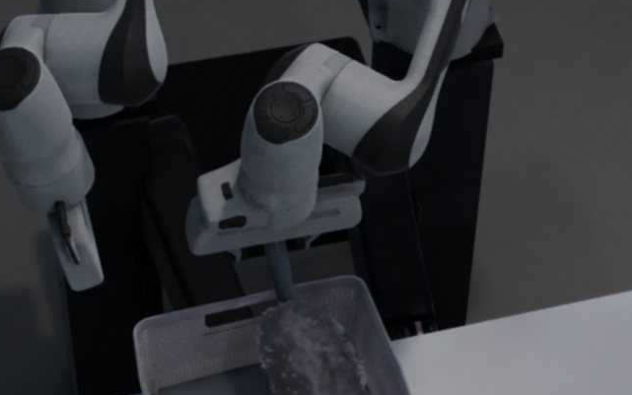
> What depth would a depth sensor at the camera report for the grey duster at (298, 367)?
(A) 4.6 meters
(B) 2.3 meters
(B)
> Hey, which is nearer the camera, point (255, 152) or point (387, 41)?
(A) point (255, 152)
(B) point (387, 41)
(A)
> Quick one: point (115, 318) or point (554, 394), which is farther out from the camera?
(A) point (115, 318)
(B) point (554, 394)
(A)
> Point (130, 262) and point (530, 57): which one is nearer to the camera?
(A) point (530, 57)
(B) point (130, 262)
(B)
> Looking at this photo, what's the depth of point (439, 226)?
(A) 4.7 meters
(B) 3.2 meters
(B)
> Judging from the image, how far is the grey duster at (298, 367) from point (130, 262)?
(A) 0.8 meters
(B) 1.6 meters
(A)
